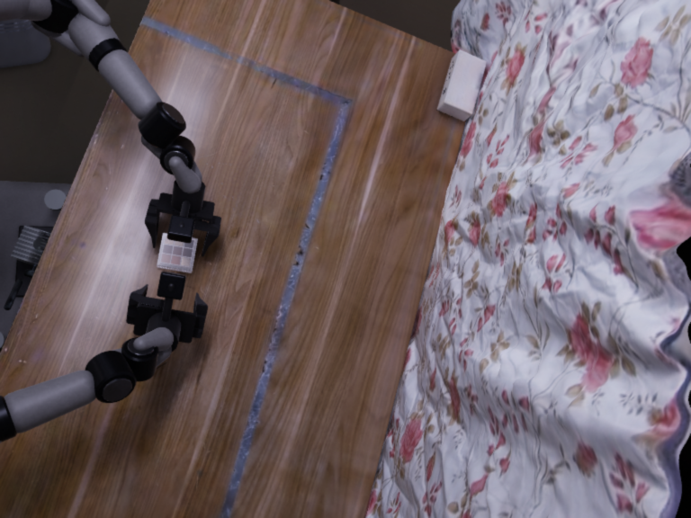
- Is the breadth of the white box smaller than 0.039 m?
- No
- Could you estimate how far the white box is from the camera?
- 1.58 m
